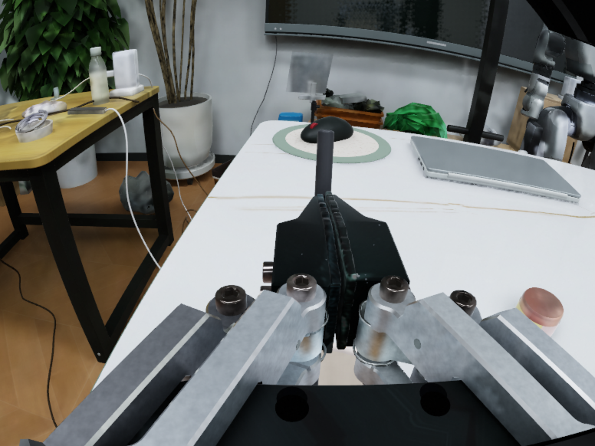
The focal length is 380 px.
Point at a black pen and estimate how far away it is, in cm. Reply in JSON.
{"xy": [326, 149], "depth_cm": 12.4}
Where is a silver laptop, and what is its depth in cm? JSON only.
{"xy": [475, 160], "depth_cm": 60.8}
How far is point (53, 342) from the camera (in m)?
1.150
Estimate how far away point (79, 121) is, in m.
0.907
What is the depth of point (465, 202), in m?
0.505
